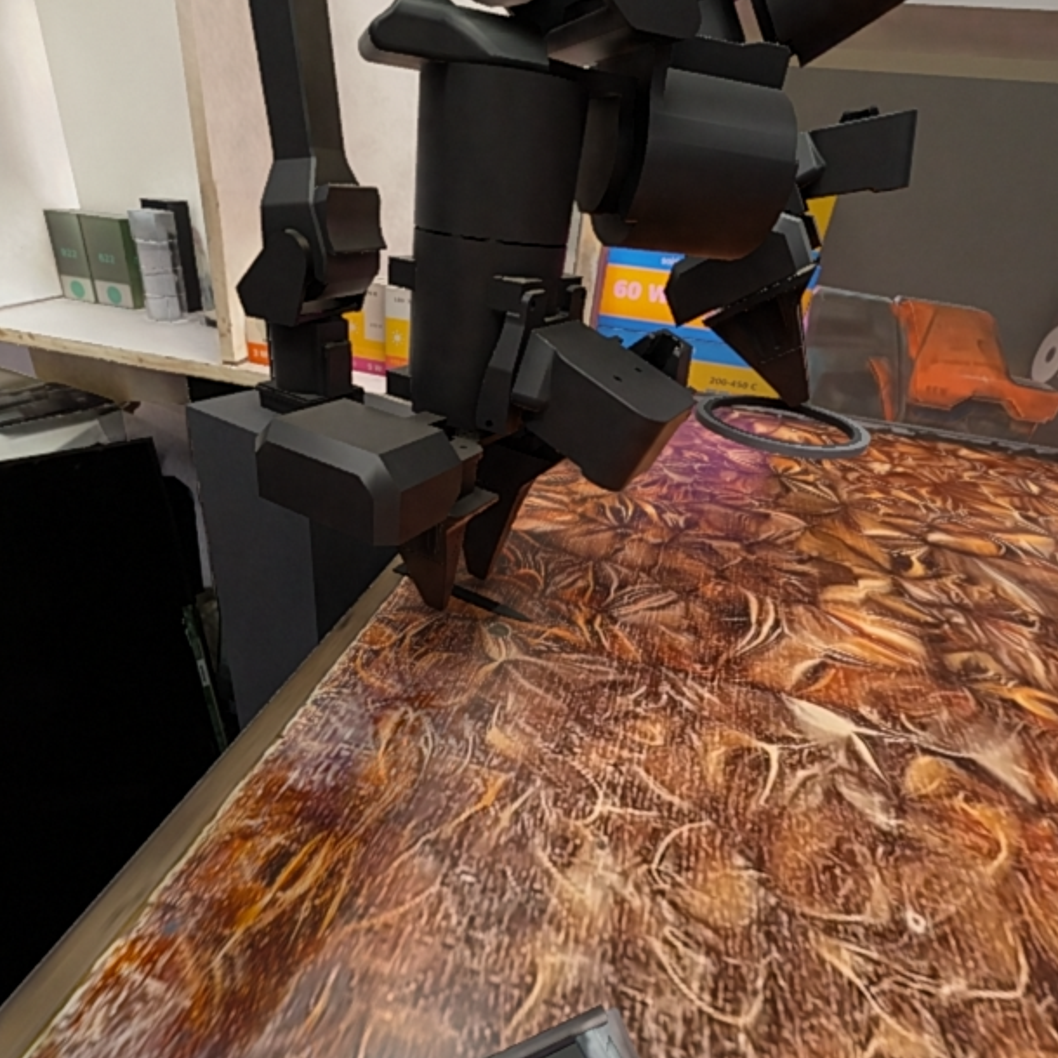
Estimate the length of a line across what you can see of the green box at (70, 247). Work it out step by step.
Real span ≈ 13.7 cm
Opposite edges: (66, 298), (74, 208)
Span in the image = √((74 − 66)² + (298 − 208)²) = 90 px
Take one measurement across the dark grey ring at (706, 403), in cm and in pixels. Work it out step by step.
Real span ≈ 8.9 cm
Opposite edges: (695, 408), (868, 445)
Span in the image = √((868 − 695)² + (445 − 408)²) = 177 px
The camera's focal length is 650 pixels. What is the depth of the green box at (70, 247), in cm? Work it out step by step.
Depth = focal length × real span ÷ span in the image = 650 × 13.7 ÷ 90 = 98.9 cm
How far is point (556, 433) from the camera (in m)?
0.230
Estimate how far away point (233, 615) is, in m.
0.623
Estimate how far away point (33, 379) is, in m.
1.098
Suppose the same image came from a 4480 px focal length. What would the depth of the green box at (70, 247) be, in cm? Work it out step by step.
Depth = focal length × real span ÷ span in the image = 4480 × 13.7 ÷ 90 = 682.0 cm
